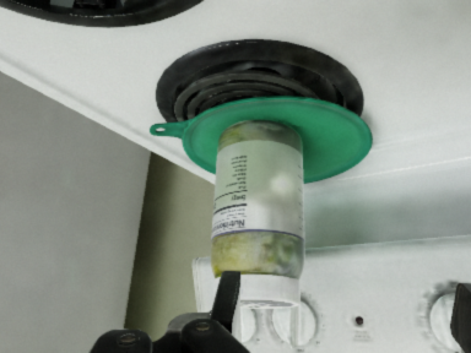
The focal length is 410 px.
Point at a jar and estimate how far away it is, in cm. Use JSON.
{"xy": [266, 196], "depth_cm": 34.1}
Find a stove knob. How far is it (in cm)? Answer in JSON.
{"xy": [302, 330], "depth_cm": 42.1}
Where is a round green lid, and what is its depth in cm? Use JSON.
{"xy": [326, 136], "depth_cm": 40.6}
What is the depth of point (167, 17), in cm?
28.4
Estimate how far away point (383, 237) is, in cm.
45.2
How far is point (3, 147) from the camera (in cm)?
55.1
